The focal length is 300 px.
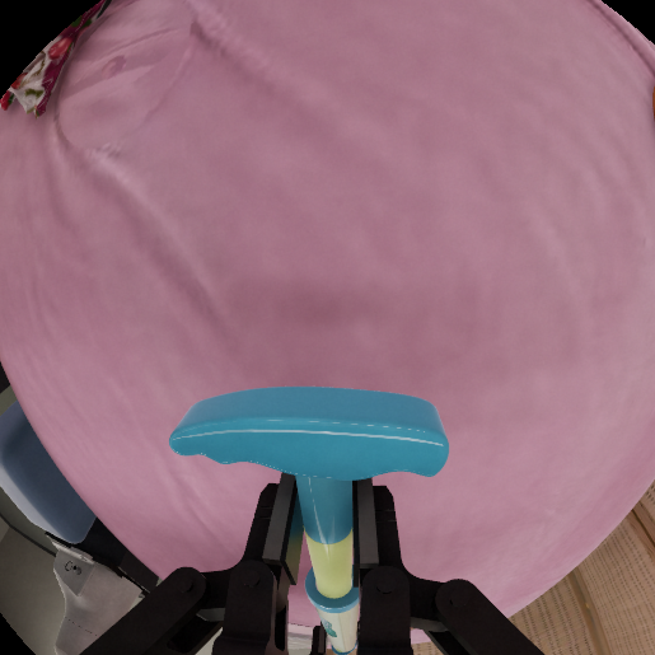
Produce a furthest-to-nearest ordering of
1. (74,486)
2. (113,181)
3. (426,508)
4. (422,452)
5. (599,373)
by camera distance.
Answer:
1. (74,486)
2. (426,508)
3. (599,373)
4. (113,181)
5. (422,452)

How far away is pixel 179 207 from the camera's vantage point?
11.0cm

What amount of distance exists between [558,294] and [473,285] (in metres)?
0.05

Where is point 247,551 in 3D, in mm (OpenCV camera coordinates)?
(-25, 64, 68)

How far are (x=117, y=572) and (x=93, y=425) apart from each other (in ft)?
1.43

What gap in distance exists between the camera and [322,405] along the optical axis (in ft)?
0.23

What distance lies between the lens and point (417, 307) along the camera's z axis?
0.12 metres

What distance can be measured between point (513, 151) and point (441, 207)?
0.04 metres

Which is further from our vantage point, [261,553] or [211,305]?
[211,305]

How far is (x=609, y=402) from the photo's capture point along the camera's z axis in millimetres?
137

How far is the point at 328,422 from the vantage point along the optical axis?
6.5 cm

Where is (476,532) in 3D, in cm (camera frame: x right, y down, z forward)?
(12.7, 17.5, 19.2)

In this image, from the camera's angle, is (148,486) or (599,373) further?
(148,486)

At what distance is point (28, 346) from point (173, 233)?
6.53 inches

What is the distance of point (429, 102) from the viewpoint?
90mm

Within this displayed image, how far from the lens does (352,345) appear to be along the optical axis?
0.13 metres

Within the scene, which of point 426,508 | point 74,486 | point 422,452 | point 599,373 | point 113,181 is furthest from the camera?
point 74,486

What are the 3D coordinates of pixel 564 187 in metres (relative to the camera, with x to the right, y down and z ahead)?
(0.105, -0.068, 0.096)

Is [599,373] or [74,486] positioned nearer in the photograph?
[599,373]

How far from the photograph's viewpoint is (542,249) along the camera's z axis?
0.355 feet

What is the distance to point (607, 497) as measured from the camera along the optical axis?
184 millimetres

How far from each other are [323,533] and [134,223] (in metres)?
0.15

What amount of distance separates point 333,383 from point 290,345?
0.03 m
